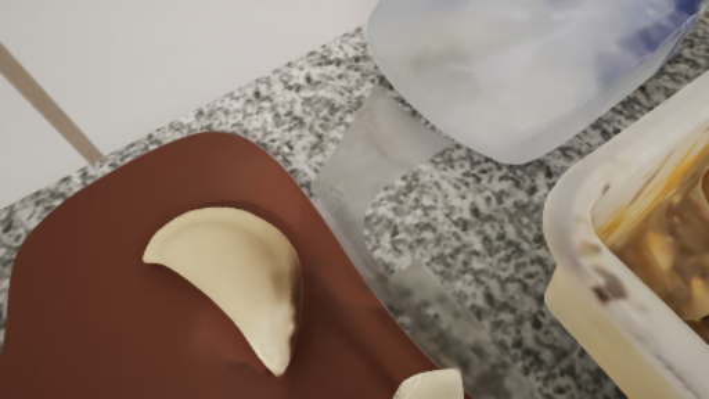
how far is the empanada @ 248,275 from the point at 331,337 in real life
[cm] Number only.

4.9

For the log: distance between the point at 573,18 and the point at 356,374? [cm] Number only.

23.0

The empanada @ 248,275 is how far from the camera? [cm] Number only.

21.6

Between the point at 429,101 and the point at 573,254, what's closest to the camera?

point at 573,254

